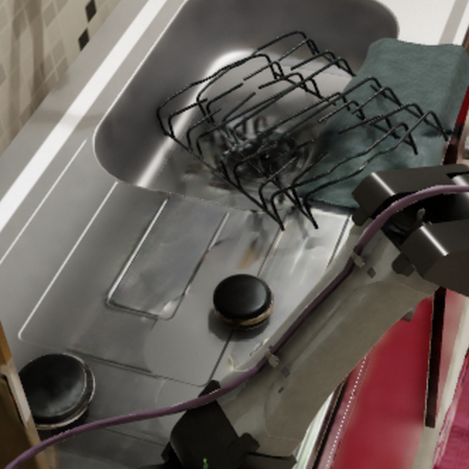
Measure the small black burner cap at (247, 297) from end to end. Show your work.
Actual size ≈ 6.3 cm
Edges: (213, 297), (269, 297)
Size in pixels = 269 - 213 = 56 px
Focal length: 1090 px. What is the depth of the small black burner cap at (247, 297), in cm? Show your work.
Depth = focal length × actual size / size in pixels = 1090 × 6.3 / 56 = 122.6 cm
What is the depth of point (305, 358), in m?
0.760
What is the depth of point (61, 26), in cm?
156.6
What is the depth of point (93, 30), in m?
1.668
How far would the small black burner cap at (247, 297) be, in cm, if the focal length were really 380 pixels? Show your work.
Depth = focal length × actual size / size in pixels = 380 × 6.3 / 56 = 42.8 cm
